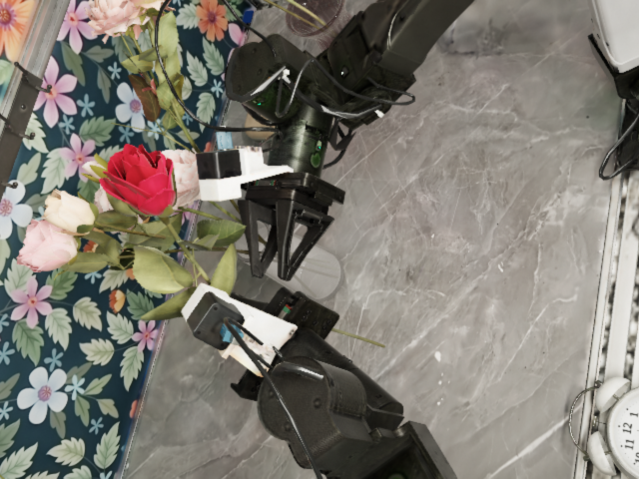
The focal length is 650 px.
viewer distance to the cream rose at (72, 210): 27.0 inches
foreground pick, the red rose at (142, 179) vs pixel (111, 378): the red rose at (142, 179)
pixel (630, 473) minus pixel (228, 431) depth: -13.3 inches
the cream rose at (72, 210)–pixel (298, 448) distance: 15.5 inches
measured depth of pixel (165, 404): 44.2 inches
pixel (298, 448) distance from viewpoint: 17.0 inches
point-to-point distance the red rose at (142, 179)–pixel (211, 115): 32.5 inches
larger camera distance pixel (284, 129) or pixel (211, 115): pixel (211, 115)
